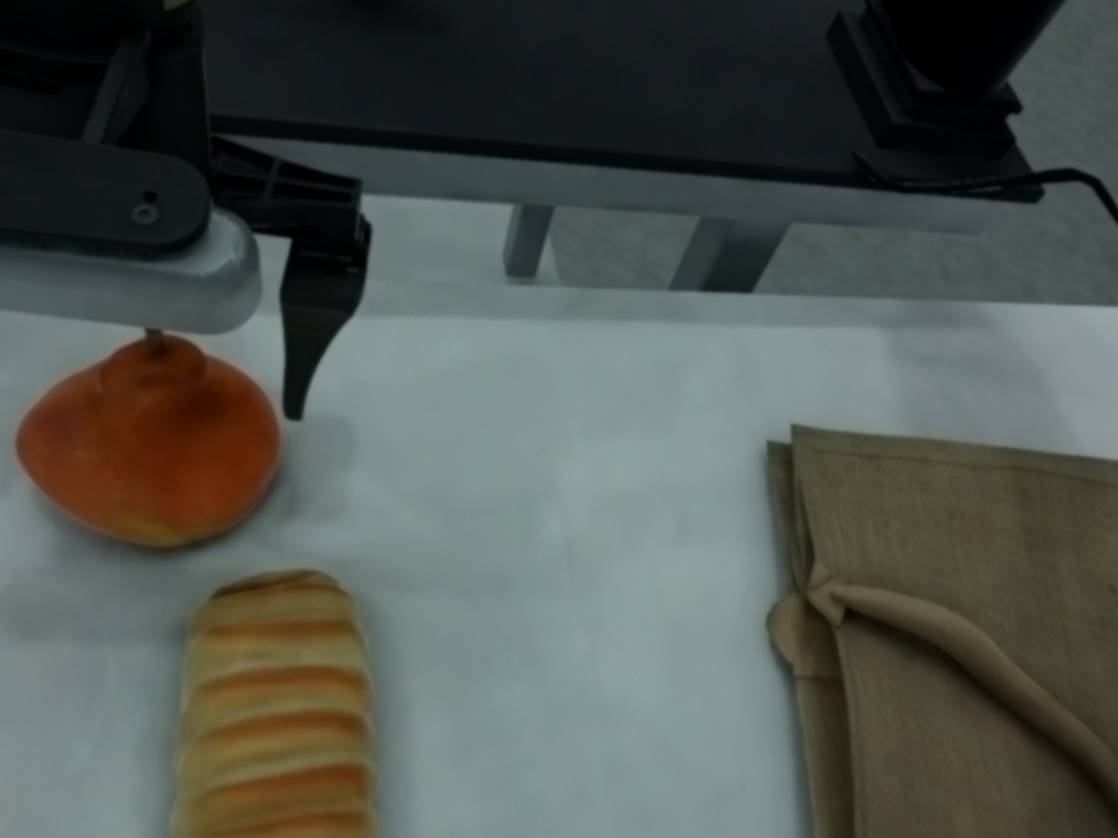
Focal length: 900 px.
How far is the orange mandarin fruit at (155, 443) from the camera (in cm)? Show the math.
Real size ≈ 7.9 cm
Endpoints: (79, 520), (233, 366)
Size in pixels = √((233 − 79)² + (520 − 366)²) = 218 px
Distance = focal length × real size ÷ size in pixels = 900 × 7.9 ÷ 218 = 32.6 cm
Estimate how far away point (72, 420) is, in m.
0.328
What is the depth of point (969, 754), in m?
0.376
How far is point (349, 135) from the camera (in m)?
0.416
